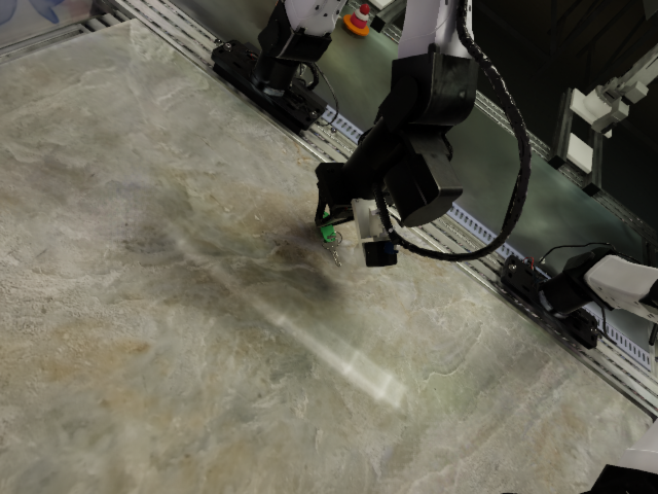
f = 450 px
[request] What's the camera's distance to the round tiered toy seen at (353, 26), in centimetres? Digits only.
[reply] 101.5
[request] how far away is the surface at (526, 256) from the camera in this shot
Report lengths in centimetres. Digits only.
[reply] 86.3
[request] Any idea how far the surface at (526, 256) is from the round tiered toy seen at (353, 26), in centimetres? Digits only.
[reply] 62.6
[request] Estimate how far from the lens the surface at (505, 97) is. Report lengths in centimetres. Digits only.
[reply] 39.4
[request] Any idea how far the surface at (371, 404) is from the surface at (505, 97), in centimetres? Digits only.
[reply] 37.3
